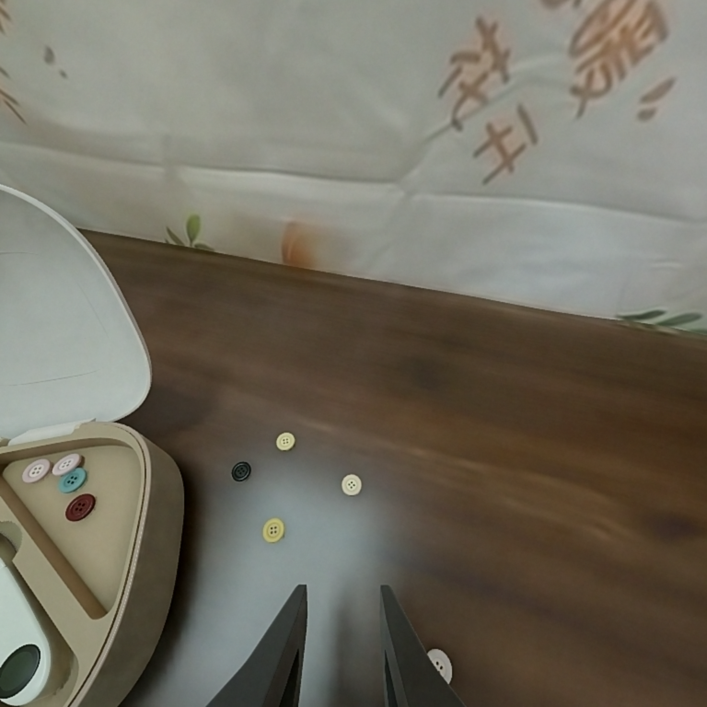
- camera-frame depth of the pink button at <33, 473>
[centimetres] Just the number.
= 14.0
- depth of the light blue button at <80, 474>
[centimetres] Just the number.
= 13.8
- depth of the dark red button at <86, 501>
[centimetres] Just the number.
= 13.1
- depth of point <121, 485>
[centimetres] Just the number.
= 13.7
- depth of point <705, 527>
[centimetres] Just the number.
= 15.4
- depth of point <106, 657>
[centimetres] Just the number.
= 9.7
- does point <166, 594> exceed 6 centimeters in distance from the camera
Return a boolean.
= True
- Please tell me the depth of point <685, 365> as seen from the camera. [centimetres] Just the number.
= 21.8
